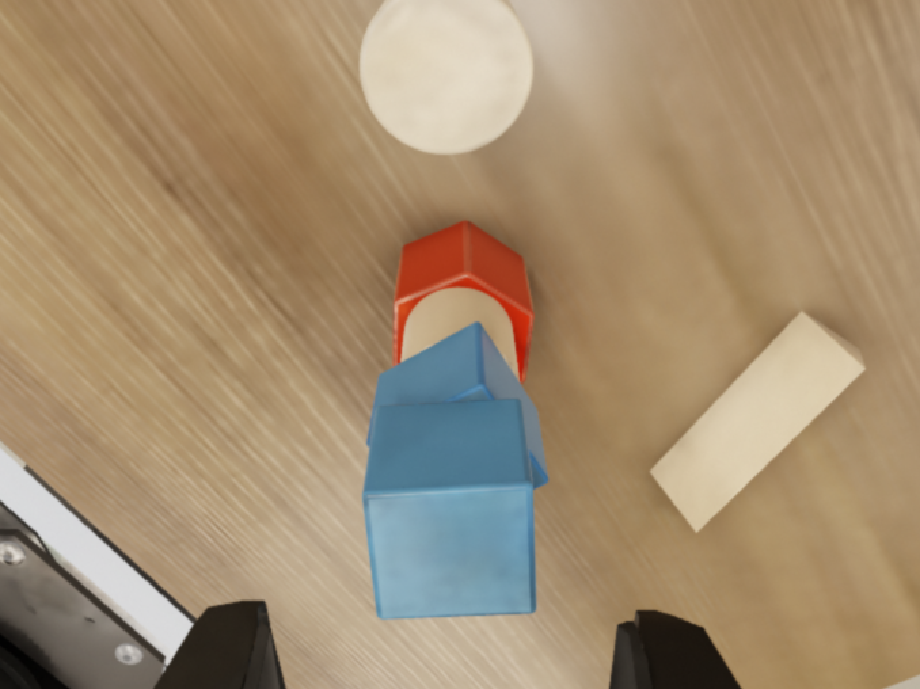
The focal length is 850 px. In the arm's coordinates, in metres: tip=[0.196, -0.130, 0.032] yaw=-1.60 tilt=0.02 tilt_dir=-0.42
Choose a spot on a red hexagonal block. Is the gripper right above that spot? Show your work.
Red hexagonal block: at (441, 255)
Going straight down, the gripper lands at: (449, 564)
Gap right in the image ≈ -0.002 m
Gap up in the image ≈ 0.016 m
Image right, in the arm's axes = (cos(yaw), sin(yaw)) = (cos(-1.60), sin(-1.60)) = (-0.029, -1.000)
Image up, in the arm's axes = (-sin(yaw), cos(yaw)) = (1.000, -0.029)
Move = gap right · image right + gap up · image up = -0.002 · (-0.029, -1.000) + 0.016 · (1.000, -0.029) = (0.016, 0.002) m
Goal = tip + move = (0.196, -0.130) + (0.016, 0.002) = (0.212, -0.128) m
Length of the move = √(0.016² + 0.002²) = 0.016 m
Lined up (within 0.02 m)? 0.016 < 0.02, so yes
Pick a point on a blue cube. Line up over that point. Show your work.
Blue cube: at (453, 509)
Going straight down, the gripper lands at: (449, 564)
Gap right in the image ≈ 0.001 m
Gap up in the image ≈ 0.012 m
Image right, in the arm's axes = (cos(yaw), sin(yaw)) = (cos(-1.60), sin(-1.60)) = (-0.029, -1.000)
Image up, in the arm's axes = (-sin(yaw), cos(yaw)) = (1.000, -0.029)
Move = gap right · image right + gap up · image up = 0.001 · (-0.029, -1.000) + 0.012 · (1.000, -0.029) = (0.012, -0.001) m
Goal = tip + move = (0.196, -0.130) + (0.012, -0.001) = (0.208, -0.131) m
Length of the move = √(0.012² + (-0.001)²) = 0.012 m
Lined up already (within 0.02 m)? 0.012 < 0.02, so yes
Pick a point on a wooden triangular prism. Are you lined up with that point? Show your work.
Wooden triangular prism: at (808, 351)
Going straight down, the gripper lands at: (449, 564)
Gap right in the image ≈ 0.112 m
Gap up in the image ≈ -0.021 m, ignoring height (the point only appears above the landing spot because of the viewpoint)
Image right, in the arm's axes = (cos(yaw), sin(yaw)) = (cos(-1.60), sin(-1.60)) = (-0.029, -1.000)
Image up, in the arm's axes = (-sin(yaw), cos(yaw)) = (1.000, -0.029)
Move = gap right · image right + gap up · image up = 0.112 · (-0.029, -1.000) + (-0.021) · (1.000, -0.029) = (-0.024, -0.111) m
Goal = tip + move = (0.196, -0.130) + (-0.024, -0.111) = (0.172, -0.241) m
Length of the move = √((-0.024)² + (-0.111)²) = 0.114 m
Lined up (within 0.02 m)? 0.114 ≥ 0.02, so no
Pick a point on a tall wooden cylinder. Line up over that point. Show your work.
Tall wooden cylinder: at (413, 79)
Going straight down, the gripper lands at: (449, 564)
Gap right in the image ≈ -0.006 m
Gap up in the image ≈ 0.077 m
Image right, in the arm's axes = (cos(yaw), sin(yaw)) = (cos(-1.60), sin(-1.60)) = (-0.029, -1.000)
Image up, in the arm's axes = (-sin(yaw), cos(yaw)) = (1.000, -0.029)
Move = gap right · image right + gap up · image up = -0.006 · (-0.029, -1.000) + 0.077 · (1.000, -0.029) = (0.077, 0.004) m
Goal = tip + move = (0.196, -0.130) + (0.077, 0.004) = (0.273, -0.126) m
Length of the move = √(0.077² + 0.004²) = 0.077 m
Lined up already (within 0.02 m)? 0.077 ≥ 0.02, so no
